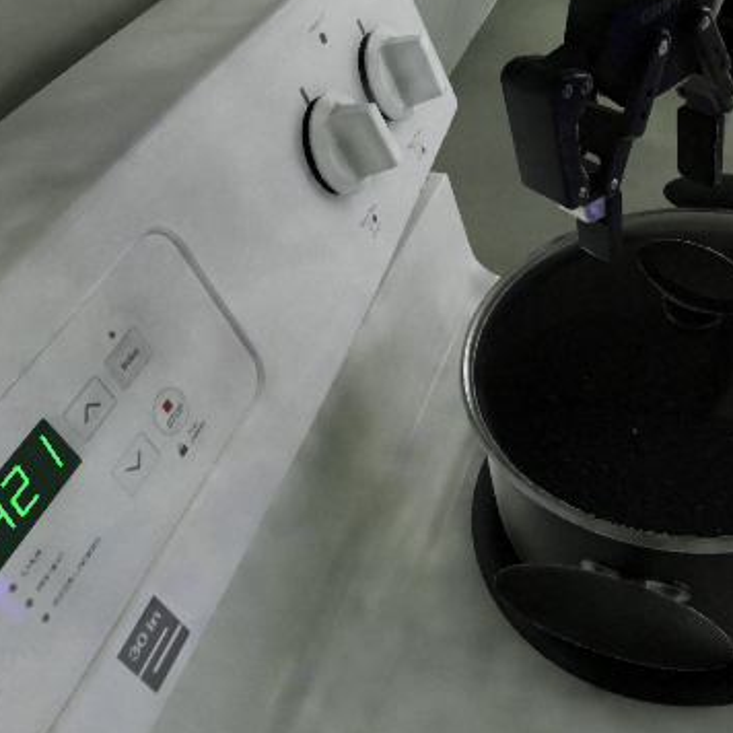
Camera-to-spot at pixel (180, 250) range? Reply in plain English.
Relative to the camera, the spot at pixel (180, 250) sits at a depth of 15.9in.
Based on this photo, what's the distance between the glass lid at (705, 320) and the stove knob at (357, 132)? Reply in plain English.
The glass lid at (705, 320) and the stove knob at (357, 132) sit about 7.5in from each other.
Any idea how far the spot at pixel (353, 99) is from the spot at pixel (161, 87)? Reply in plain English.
The real-world distance between the spot at pixel (353, 99) and the spot at pixel (161, 87) is approximately 4.9in.
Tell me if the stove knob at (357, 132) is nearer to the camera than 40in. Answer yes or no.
Yes.
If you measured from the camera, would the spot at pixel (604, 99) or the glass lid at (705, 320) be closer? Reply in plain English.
In the comparison between the spot at pixel (604, 99) and the glass lid at (705, 320), the closer to the camera is the glass lid at (705, 320).
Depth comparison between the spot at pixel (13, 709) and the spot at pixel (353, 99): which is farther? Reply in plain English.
For the spot at pixel (13, 709) versus the spot at pixel (353, 99), the deeper object is the spot at pixel (353, 99).
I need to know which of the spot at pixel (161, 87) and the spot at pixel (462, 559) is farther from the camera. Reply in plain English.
Seen from the camera, of the spot at pixel (161, 87) and the spot at pixel (462, 559) the further one is the spot at pixel (462, 559).
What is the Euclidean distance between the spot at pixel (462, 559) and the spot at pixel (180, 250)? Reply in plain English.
From the spot at pixel (462, 559) to the spot at pixel (180, 250) it is 10.1in.
